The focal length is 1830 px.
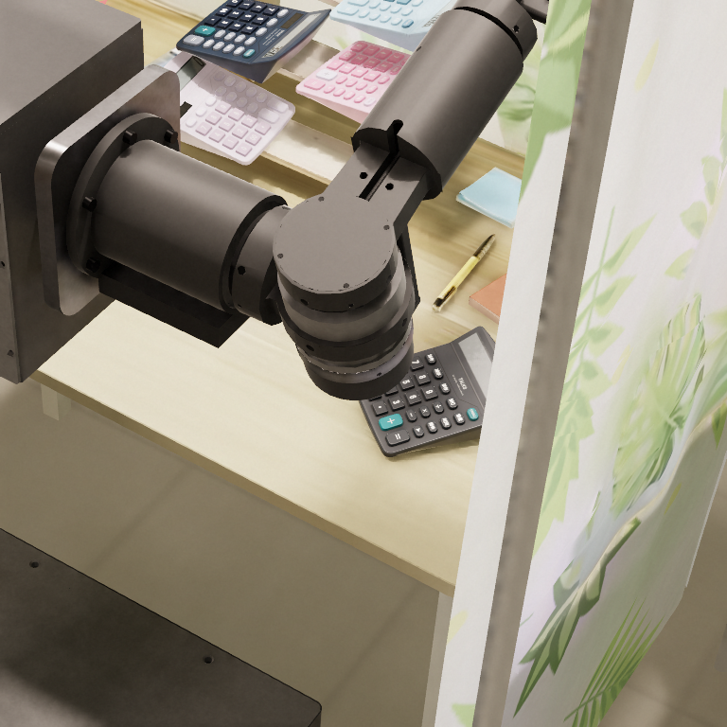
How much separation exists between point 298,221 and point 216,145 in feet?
2.528

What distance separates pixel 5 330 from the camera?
1400 millimetres

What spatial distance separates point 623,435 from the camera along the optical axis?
165.8 centimetres

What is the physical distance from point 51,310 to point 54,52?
21.0 centimetres

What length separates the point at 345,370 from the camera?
1.307 meters

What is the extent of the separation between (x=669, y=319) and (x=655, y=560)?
46.2 cm

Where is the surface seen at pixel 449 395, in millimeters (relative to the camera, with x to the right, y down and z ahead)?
(84, 31, 1788)

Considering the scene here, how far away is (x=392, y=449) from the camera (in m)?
1.749

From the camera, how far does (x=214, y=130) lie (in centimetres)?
201.4

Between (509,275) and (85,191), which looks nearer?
(509,275)

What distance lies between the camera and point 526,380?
4.059 ft

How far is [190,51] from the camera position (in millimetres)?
2032

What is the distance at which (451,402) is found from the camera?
5.832 ft

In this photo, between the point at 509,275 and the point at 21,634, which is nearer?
the point at 509,275

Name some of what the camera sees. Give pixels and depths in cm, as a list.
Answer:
- dark blue calculator [266,32]: 203.9 cm

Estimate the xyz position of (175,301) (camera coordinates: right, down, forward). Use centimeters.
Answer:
(-14.0, -4.6, 135.9)

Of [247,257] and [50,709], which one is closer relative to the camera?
[247,257]

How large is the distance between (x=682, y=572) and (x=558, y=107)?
125.3 centimetres
